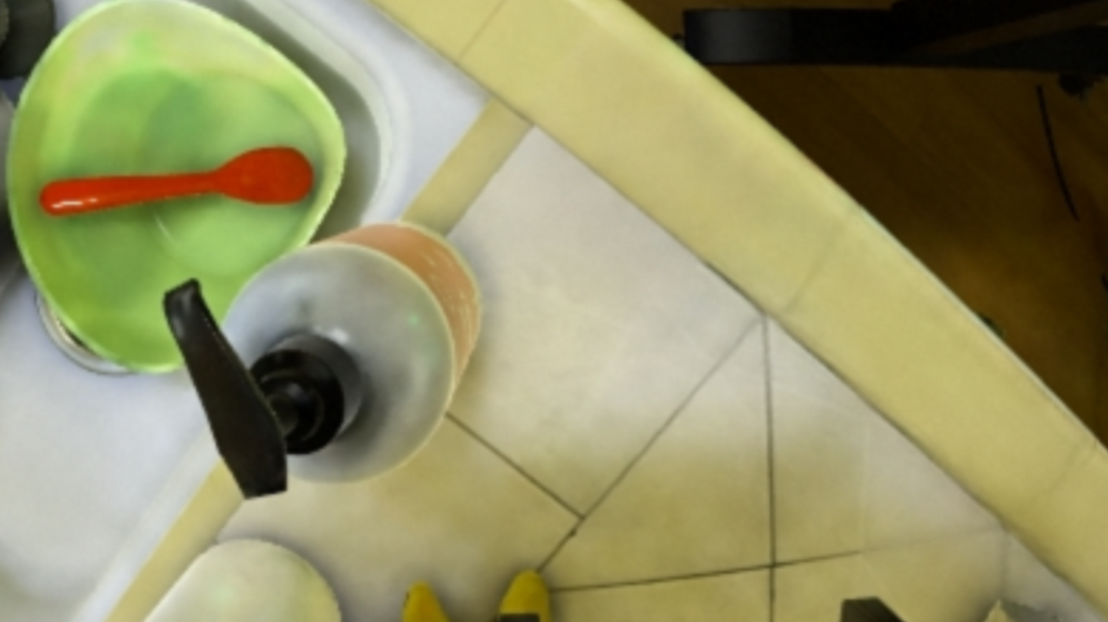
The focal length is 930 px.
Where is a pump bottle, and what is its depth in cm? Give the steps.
Location: (421, 319)
Endpoints: (321, 241), (417, 454)
Size in the image = √((417 - 321)² + (454 - 241)²) = 234 px
Real size ≈ 6.1 cm
Distance = focal length · real size / size in the image = 930 · 6.1 / 234 = 24.2 cm
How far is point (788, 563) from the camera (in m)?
0.365
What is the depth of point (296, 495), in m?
0.369
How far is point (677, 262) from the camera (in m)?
0.350
